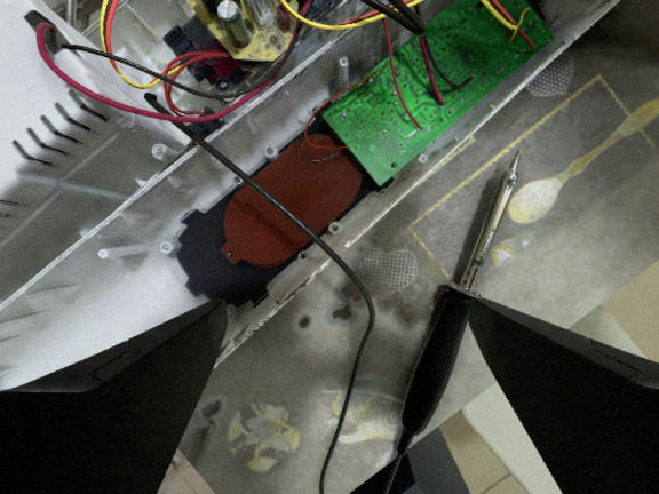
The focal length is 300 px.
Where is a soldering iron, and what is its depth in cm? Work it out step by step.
Position in the image: (434, 377)
Endpoints: (399, 452), (521, 146)
Size in the image = √((521 - 399)² + (452 - 146)²) = 329 px
True size ≈ 23.1 cm
Distance from the camera = focal length · true size / size in the image = 300 · 23.1 / 329 = 21.1 cm
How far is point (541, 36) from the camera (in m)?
0.192
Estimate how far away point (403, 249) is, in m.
0.225
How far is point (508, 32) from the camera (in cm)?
19.2
